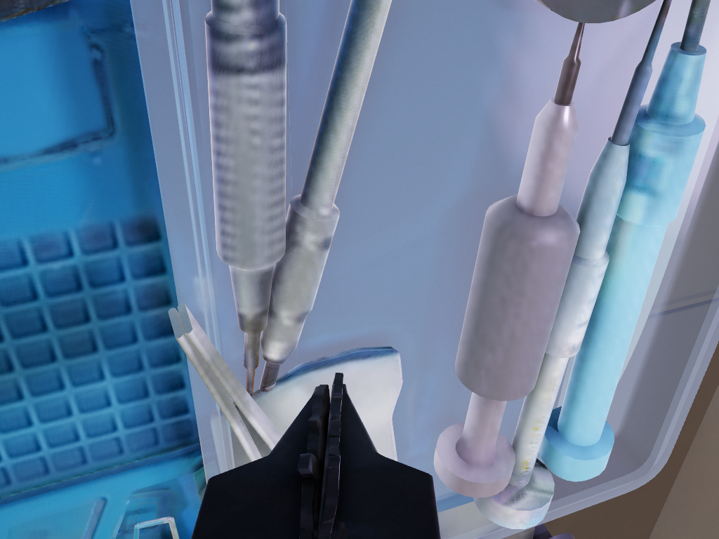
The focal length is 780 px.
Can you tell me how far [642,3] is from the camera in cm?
12.7

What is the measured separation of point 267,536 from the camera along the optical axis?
80mm

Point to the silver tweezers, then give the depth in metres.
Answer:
(194,345), 0.120 metres

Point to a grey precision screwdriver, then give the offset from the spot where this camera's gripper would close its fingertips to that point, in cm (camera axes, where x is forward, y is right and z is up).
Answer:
[549, 235], offset (1.4, 3.9, 2.4)

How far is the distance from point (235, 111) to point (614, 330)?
0.332 feet

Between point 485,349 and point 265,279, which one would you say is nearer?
point 265,279

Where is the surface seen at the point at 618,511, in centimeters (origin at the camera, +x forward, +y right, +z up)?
(89.4, 29.7, -27.8)

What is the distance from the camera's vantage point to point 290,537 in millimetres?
80

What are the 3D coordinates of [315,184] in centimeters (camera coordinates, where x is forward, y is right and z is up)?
(12.7, -0.7, 1.4)

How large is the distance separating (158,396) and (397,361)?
54 millimetres

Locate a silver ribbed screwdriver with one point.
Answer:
[259,55]

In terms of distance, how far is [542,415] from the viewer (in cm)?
18.2

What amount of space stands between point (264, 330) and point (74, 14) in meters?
0.06

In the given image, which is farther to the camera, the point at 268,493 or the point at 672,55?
the point at 672,55

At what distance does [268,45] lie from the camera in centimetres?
10.5

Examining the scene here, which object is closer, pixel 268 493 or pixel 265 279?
pixel 268 493

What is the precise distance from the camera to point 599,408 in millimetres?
186

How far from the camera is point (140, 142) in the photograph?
0.14 m

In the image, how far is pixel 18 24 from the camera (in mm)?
118
